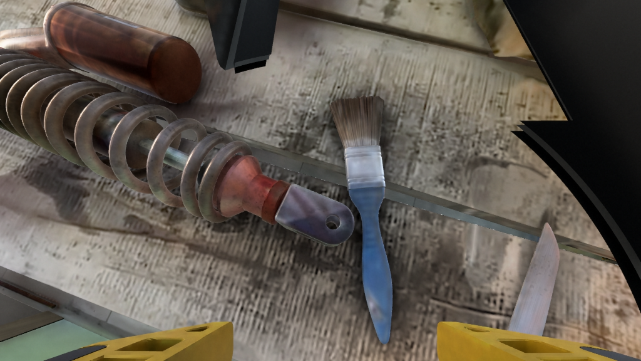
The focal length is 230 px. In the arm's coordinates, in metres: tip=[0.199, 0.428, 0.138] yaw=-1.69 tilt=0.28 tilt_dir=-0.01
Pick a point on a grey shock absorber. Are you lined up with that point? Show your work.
Grey shock absorber: pixel (82, 135)
Spot straight below the gripper: (330, 287)
Error right in the picture: about -0.144 m
Error up in the picture: about 0.093 m
Picture right, in the arm's axes = (cos(yaw), sin(yaw)) = (cos(-1.69), sin(-1.69)) = (-0.119, -0.993)
Picture up, in the arm's axes = (-sin(yaw), cos(yaw)) = (0.993, -0.119)
Move = error right * picture right + error up * picture up = -0.144 * (-0.119, -0.993) + 0.093 * (0.993, -0.119) = (0.109, 0.132) m
New position = tip + move = (0.199, 0.428) + (0.109, 0.132) = (0.308, 0.560) m
Distance to move = sqrt(0.109^2 + 0.132^2) = 0.171 m
Lined up (within 0.02 m)? 0.171 >= 0.02, so no
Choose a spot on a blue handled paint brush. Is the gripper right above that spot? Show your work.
Blue handled paint brush: pixel (364, 166)
Spot straight below the gripper: (330, 287)
Error right in the picture: about 0.026 m
Error up in the picture: about 0.086 m
Picture right, in the arm's axes = (cos(yaw), sin(yaw)) = (cos(-1.69), sin(-1.69)) = (-0.119, -0.993)
Picture up, in the arm's axes = (-sin(yaw), cos(yaw)) = (0.993, -0.119)
Move = error right * picture right + error up * picture up = 0.026 * (-0.119, -0.993) + 0.086 * (0.993, -0.119) = (0.082, -0.036) m
New position = tip + move = (0.199, 0.428) + (0.082, -0.036) = (0.281, 0.392) m
Distance to move = sqrt(0.082^2 + (-0.036)^2) = 0.090 m
Lined up (within 0.02 m)? 0.090 >= 0.02, so no
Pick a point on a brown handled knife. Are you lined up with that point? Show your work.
Brown handled knife: pixel (521, 321)
Spot straight below the gripper: (330, 287)
Error right in the picture: about 0.121 m
Error up in the picture: about -0.019 m
Picture right, in the arm's axes = (cos(yaw), sin(yaw)) = (cos(-1.69), sin(-1.69)) = (-0.119, -0.993)
Picture up, in the arm's axes = (-sin(yaw), cos(yaw)) = (0.993, -0.119)
Move = error right * picture right + error up * picture up = 0.121 * (-0.119, -0.993) + (-0.019) * (0.993, -0.119) = (-0.033, -0.118) m
New position = tip + move = (0.199, 0.428) + (-0.033, -0.118) = (0.166, 0.310) m
Distance to move = sqrt((-0.033)^2 + (-0.118)^2) = 0.123 m
Lined up (within 0.02 m)? 0.123 >= 0.02, so no
